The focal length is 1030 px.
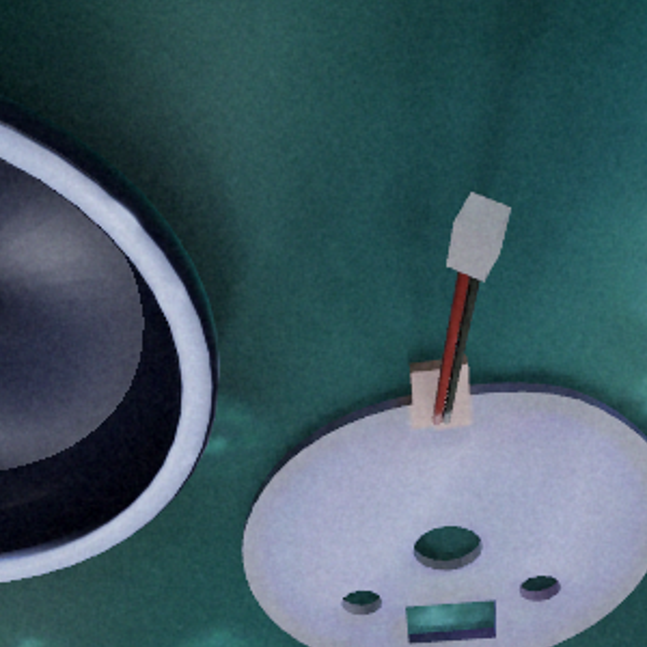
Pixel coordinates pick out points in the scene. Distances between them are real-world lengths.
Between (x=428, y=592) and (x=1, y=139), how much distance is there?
0.087 meters

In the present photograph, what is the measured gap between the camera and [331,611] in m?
0.143

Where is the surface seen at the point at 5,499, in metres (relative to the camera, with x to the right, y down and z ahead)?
(-0.039, 0.021, 0.124)

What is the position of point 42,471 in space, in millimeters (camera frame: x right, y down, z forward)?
(-34, 18, 123)

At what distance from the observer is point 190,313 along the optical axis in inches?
3.78

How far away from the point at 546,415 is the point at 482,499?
16 mm

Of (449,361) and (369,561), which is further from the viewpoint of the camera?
(369,561)

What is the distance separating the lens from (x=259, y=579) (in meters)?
0.138

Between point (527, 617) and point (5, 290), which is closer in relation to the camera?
point (5, 290)

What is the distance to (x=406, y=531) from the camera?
13.3cm

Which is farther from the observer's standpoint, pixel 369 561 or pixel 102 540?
pixel 369 561

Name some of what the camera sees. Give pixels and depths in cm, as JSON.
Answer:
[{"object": "wired disc", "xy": [311, 538], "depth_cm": 13.3}]

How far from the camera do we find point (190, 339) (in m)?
0.098

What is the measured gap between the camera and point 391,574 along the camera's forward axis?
5.45 inches

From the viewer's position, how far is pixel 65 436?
0.120 metres

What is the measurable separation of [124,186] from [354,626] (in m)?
0.081

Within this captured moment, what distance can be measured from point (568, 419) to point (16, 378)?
0.063 metres

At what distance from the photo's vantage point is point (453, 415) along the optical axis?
120mm
